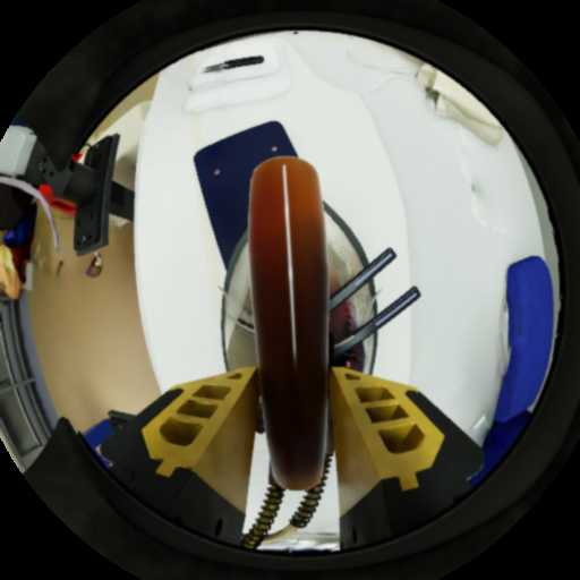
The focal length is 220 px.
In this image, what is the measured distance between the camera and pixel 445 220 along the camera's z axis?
0.740ft

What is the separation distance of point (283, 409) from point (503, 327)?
1.125 ft

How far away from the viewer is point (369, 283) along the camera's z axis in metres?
0.171

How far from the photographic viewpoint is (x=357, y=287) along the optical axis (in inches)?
4.89

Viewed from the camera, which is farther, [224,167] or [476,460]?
[224,167]

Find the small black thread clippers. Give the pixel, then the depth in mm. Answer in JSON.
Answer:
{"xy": [248, 59], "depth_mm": 209}

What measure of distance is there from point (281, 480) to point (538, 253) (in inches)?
19.32

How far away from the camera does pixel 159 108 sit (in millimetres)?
234

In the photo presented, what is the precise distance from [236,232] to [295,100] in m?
0.204

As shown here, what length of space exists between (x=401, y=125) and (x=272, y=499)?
0.418 m

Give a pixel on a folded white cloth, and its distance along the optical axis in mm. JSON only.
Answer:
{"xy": [244, 83], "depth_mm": 220}

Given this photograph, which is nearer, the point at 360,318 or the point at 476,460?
the point at 476,460

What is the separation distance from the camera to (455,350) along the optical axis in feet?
0.755

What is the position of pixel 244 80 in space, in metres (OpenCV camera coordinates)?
(-0.067, -0.304, 0.220)

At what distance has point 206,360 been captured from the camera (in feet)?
0.790

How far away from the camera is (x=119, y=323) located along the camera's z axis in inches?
39.77

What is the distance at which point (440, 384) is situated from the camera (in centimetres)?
23.2

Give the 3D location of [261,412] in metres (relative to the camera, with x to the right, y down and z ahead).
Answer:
(-0.021, 0.089, 0.145)

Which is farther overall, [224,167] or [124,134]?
[124,134]
